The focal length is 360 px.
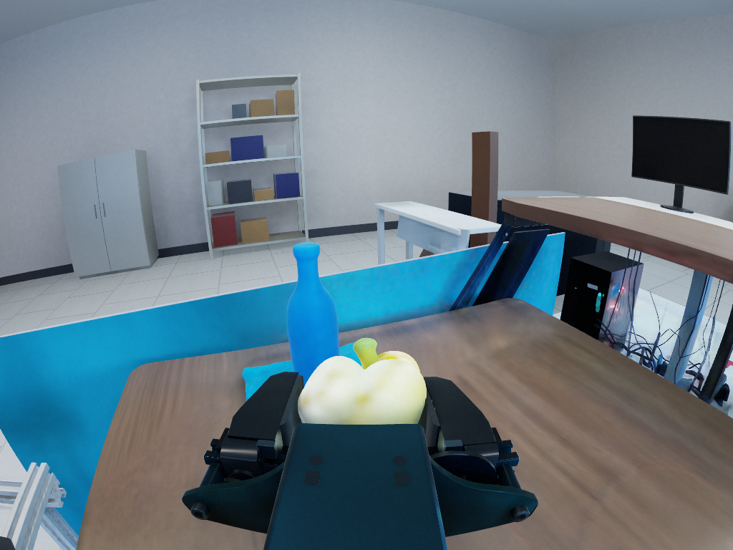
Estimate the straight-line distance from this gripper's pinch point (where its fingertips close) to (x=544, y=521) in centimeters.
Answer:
12.6

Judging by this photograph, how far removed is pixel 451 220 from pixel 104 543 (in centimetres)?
145.1

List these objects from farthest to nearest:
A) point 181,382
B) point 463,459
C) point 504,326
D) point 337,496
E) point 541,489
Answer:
point 504,326
point 181,382
point 541,489
point 463,459
point 337,496

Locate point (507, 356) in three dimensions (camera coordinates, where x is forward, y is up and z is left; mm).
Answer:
(310, -75, -129)

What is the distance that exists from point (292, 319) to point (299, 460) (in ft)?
0.548

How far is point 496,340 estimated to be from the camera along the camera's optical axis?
339 millimetres

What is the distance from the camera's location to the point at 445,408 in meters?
0.113

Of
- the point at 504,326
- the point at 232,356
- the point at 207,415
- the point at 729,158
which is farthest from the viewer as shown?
the point at 729,158

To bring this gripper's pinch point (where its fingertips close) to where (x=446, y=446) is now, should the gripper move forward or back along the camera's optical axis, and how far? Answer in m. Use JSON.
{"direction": "back", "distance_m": 0.051}

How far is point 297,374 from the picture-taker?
139mm

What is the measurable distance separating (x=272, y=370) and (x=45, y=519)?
28.9 cm

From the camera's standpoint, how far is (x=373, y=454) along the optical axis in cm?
6.4

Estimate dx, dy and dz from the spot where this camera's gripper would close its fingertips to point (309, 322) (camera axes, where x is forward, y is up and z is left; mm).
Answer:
(77, 20, 33)

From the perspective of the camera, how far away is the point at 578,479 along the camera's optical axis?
0.549 feet

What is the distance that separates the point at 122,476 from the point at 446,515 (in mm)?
211

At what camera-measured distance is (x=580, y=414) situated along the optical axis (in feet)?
0.729

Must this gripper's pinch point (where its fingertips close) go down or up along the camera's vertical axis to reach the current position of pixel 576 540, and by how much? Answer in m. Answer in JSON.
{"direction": "down", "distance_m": 0.086}

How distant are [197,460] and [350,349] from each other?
158 millimetres

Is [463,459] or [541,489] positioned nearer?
[463,459]

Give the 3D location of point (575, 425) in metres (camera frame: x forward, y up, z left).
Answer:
(0.212, -0.107, -0.148)

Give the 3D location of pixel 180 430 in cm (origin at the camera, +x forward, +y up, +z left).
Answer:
(22.2, -11.2, 13.5)

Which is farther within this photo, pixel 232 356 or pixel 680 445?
pixel 232 356

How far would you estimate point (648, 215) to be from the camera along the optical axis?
301 mm

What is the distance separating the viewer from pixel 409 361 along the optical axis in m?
0.139

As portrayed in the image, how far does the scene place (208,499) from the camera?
0.080m

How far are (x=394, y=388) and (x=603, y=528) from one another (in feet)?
0.504

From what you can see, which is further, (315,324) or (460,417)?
(315,324)
